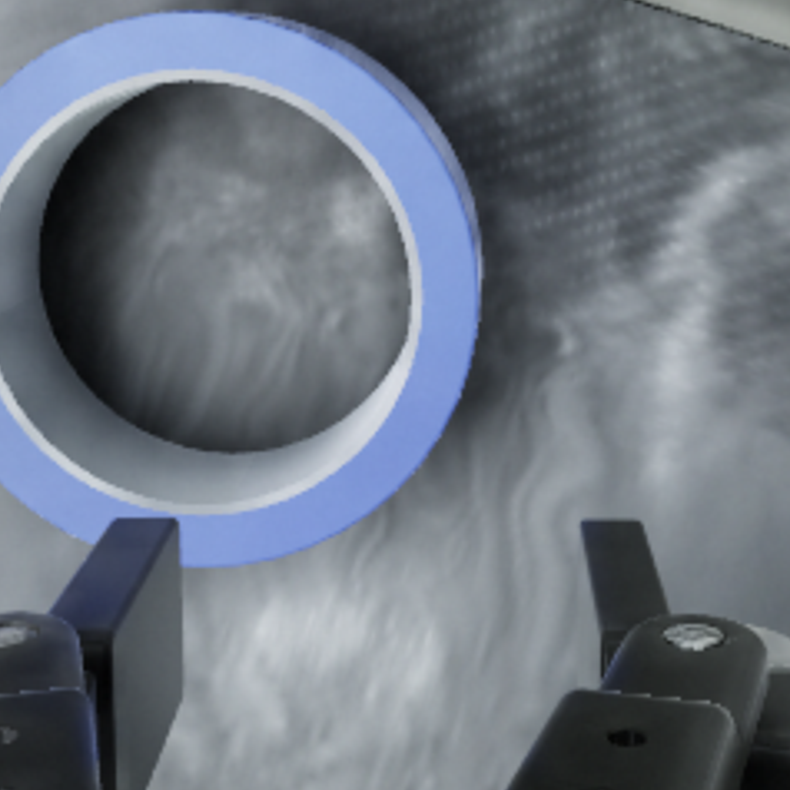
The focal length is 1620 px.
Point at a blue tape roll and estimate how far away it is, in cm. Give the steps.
Location: (297, 502)
Endpoints: (199, 10), (199, 567)
Apparent span = 567 - 10 = 557 px
Real span: about 10.5 cm
Depth = focal length * real span / apparent span = 1620 * 10.5 / 557 = 30.5 cm
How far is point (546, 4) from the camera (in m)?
0.330
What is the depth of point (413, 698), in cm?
34.9
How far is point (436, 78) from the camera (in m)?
0.333
